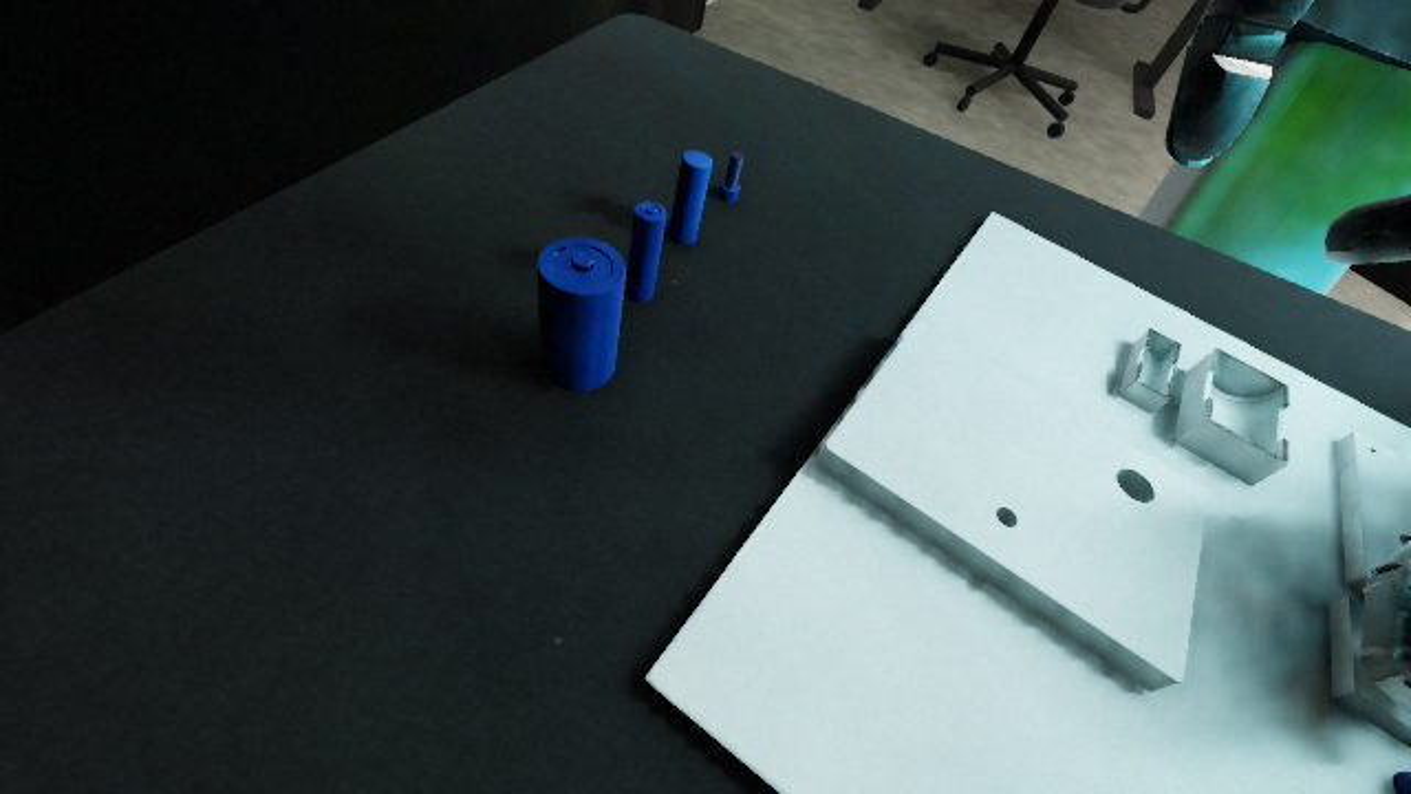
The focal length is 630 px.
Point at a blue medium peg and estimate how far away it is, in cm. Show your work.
Position in the image: (699, 164)
Edges: (680, 244), (698, 151)
Size in pixels = √((698 - 680)² + (244 - 151)²) = 95 px
Physical size ≈ 5.1 cm
Depth = focal length · physical size / size in pixels = 630 · 5.1 / 95 = 33.8 cm
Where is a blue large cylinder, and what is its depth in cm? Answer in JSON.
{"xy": [572, 265], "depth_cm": 23.9}
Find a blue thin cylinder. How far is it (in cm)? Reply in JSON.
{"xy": [644, 239], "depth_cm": 28.7}
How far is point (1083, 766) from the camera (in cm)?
21.1
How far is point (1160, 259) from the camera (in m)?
0.45
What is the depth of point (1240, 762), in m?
0.22
